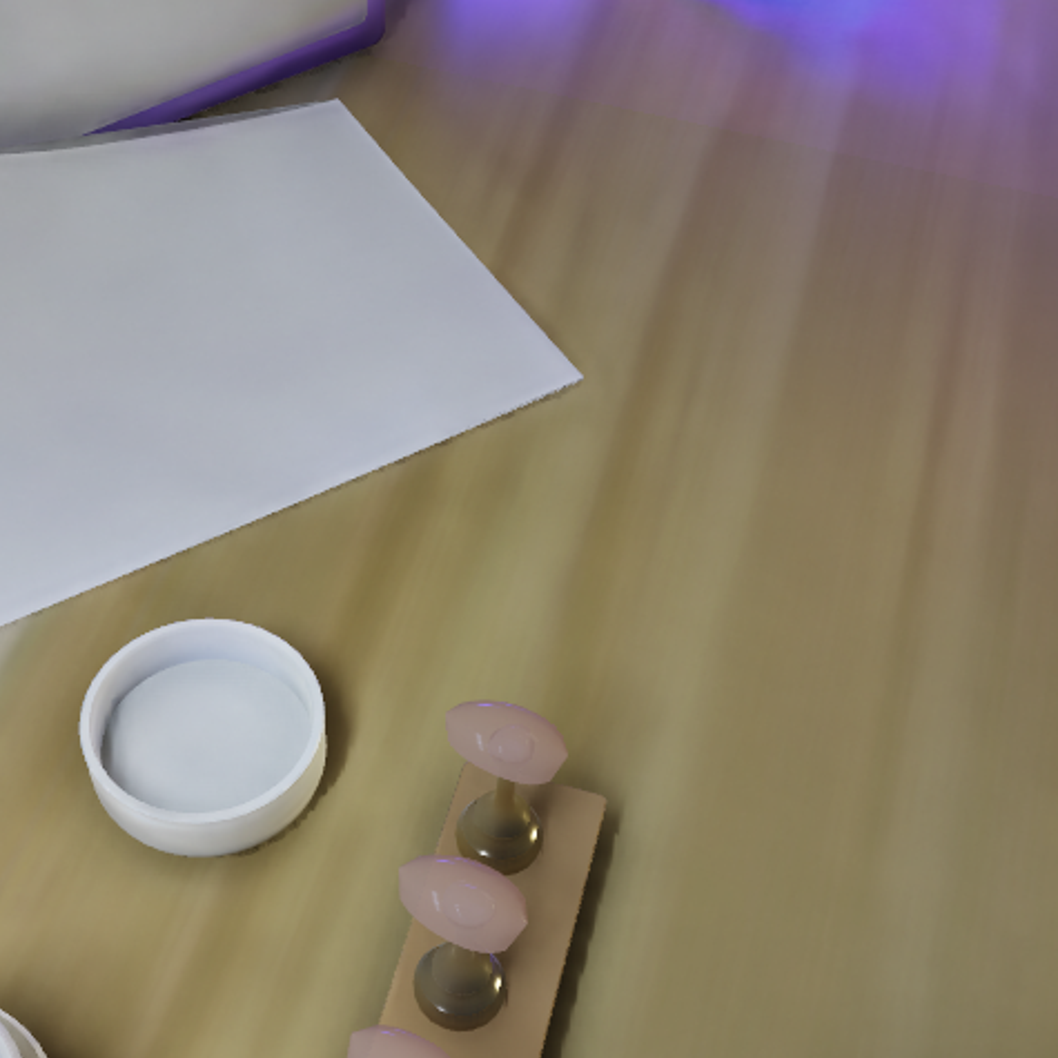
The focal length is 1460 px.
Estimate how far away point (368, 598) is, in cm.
22.2
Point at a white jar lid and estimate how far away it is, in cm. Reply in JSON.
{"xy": [157, 753], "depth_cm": 20.3}
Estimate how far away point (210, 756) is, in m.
0.20
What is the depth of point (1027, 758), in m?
0.20
